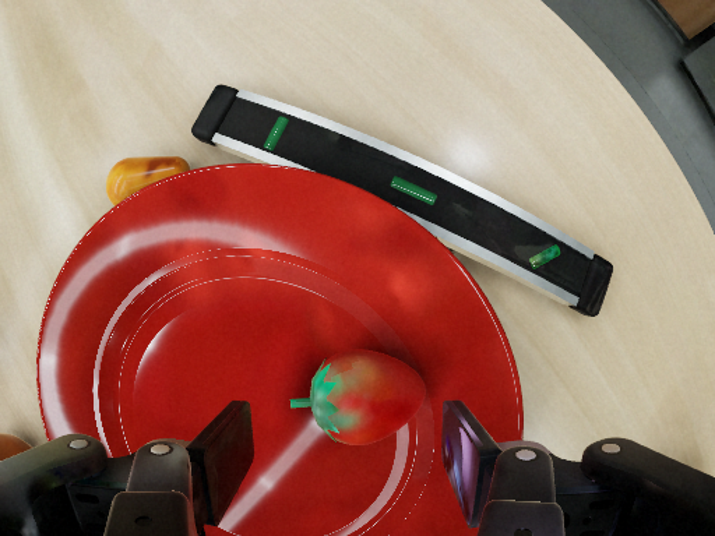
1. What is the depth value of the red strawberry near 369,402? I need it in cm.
12.5 cm.
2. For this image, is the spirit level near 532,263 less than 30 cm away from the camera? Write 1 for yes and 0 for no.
1
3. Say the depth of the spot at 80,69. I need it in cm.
17.4 cm.
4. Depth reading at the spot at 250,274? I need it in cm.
16.4 cm.
